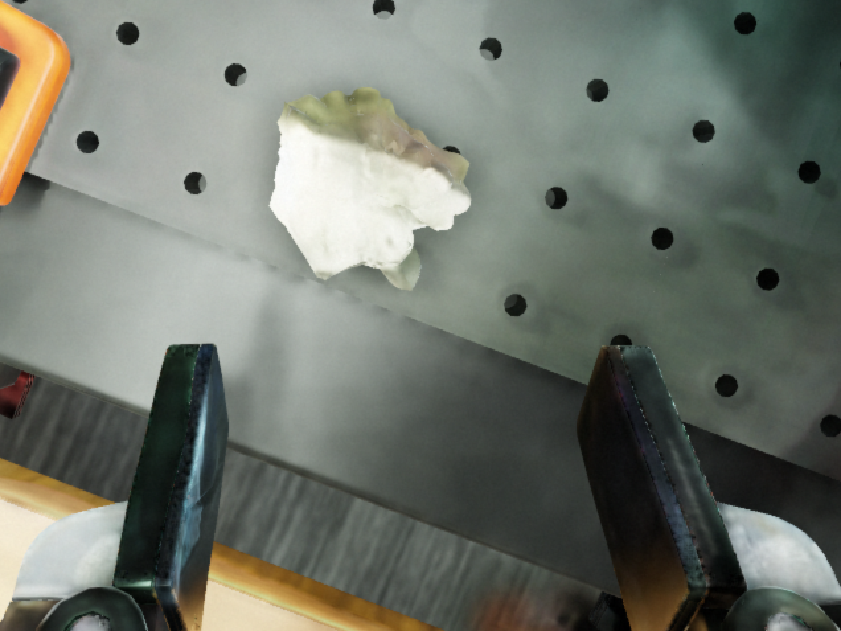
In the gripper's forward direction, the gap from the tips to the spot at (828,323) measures 40 mm.
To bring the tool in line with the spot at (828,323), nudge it right.
